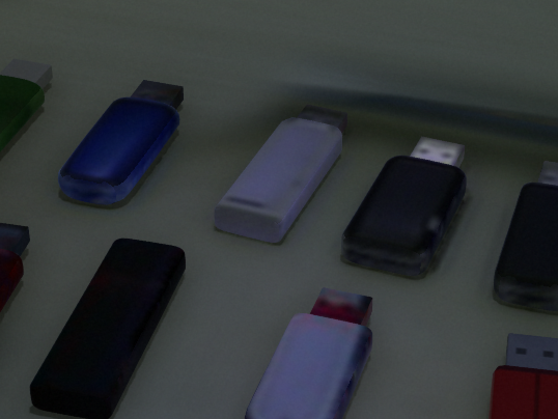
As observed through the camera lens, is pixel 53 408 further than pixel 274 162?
No

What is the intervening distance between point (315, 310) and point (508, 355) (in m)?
0.044

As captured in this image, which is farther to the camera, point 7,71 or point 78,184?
point 7,71

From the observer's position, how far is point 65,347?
0.317m

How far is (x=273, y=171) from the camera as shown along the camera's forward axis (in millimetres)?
373

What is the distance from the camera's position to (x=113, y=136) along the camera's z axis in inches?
15.14

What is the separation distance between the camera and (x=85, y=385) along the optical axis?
0.307 m

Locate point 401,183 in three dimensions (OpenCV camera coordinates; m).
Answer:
(0.031, -0.007, 0.367)

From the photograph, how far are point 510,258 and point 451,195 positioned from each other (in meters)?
0.029

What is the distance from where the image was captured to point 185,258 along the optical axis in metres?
0.347

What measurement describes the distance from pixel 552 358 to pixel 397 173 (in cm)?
7.5

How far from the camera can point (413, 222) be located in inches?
13.91

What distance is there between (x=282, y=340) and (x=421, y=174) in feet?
0.236

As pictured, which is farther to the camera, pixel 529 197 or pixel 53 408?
pixel 529 197

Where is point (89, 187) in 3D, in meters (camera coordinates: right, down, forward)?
(-0.048, -0.006, 0.370)

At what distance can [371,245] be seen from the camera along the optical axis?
0.348 metres

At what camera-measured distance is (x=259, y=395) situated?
30.5cm
